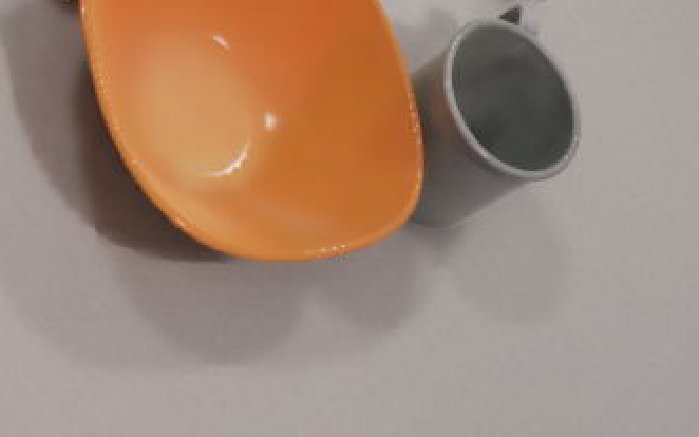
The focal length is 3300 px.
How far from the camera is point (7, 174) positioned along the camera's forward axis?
1.575 metres

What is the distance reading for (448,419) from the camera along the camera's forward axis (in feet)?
5.532

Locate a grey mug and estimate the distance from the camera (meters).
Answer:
(514,110), 1.736 meters

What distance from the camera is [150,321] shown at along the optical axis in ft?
5.232

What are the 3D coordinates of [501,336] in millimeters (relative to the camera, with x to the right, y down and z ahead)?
(79, 62, 1729)

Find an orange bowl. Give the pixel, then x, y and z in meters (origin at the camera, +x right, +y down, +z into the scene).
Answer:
(212, 129), at (-0.069, -0.045, 1.657)

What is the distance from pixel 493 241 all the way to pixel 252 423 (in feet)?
0.677

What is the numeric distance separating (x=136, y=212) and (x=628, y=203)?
13.04 inches

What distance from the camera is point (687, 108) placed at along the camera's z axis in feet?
6.162

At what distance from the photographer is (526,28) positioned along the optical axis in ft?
5.625

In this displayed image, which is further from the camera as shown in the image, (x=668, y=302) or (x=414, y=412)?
(x=668, y=302)

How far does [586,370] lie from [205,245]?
24.2cm

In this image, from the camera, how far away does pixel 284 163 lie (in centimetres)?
166.4

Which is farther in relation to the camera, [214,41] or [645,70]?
[645,70]

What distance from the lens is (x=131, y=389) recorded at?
5.162 feet

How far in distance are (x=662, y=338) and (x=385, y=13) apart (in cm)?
23.4

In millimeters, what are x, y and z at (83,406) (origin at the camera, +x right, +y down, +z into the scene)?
(-125, 89, 1553)

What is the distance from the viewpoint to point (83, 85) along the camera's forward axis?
5.323 feet

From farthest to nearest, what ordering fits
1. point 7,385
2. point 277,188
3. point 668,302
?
point 668,302 → point 277,188 → point 7,385
